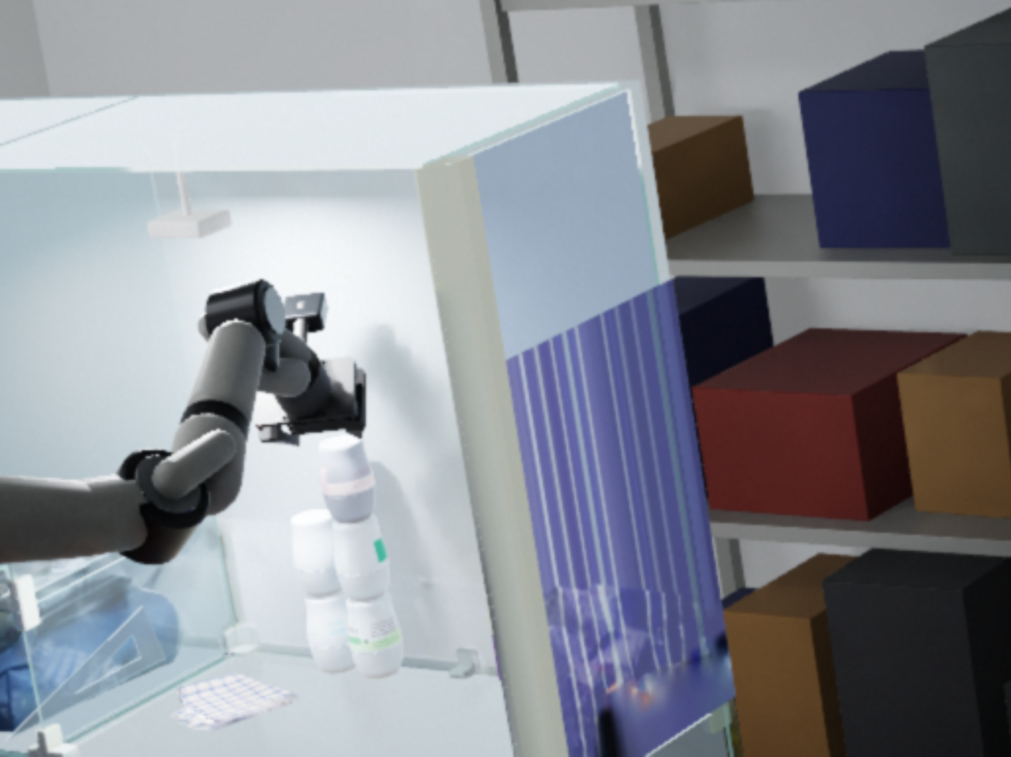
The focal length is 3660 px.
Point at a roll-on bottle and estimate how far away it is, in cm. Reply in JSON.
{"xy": [337, 466], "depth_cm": 369.4}
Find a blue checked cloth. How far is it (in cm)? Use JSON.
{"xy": [233, 704], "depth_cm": 372.3}
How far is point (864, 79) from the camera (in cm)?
542.9
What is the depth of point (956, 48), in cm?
519.2
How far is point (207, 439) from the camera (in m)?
3.277
